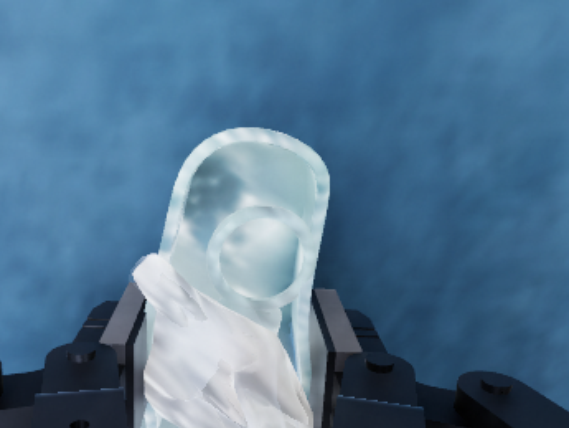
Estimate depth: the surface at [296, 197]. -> Roughly 133 mm.
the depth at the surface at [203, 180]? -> Roughly 132 mm.
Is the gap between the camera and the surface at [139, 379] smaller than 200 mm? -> Yes.
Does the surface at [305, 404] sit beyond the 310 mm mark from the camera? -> No.
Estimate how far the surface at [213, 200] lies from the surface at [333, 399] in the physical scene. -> Roughly 46 mm.
